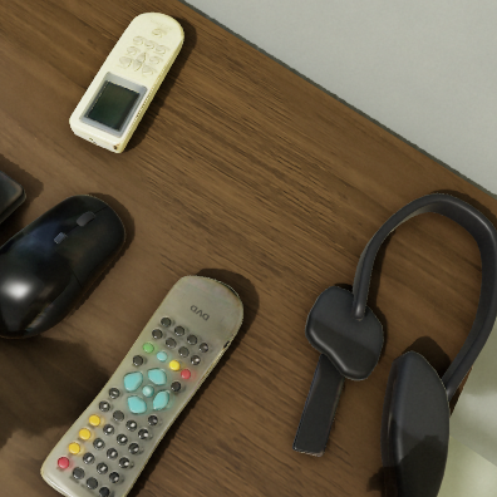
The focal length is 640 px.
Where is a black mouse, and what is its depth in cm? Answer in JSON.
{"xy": [53, 244], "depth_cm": 42.6}
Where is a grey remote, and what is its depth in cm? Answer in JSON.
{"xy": [113, 426], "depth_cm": 39.7}
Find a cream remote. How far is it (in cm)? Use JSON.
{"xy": [149, 49], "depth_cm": 52.2}
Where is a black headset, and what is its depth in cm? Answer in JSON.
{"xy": [409, 418], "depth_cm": 42.1}
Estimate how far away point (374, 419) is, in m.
0.451
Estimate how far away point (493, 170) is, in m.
0.542
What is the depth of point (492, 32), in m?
0.434
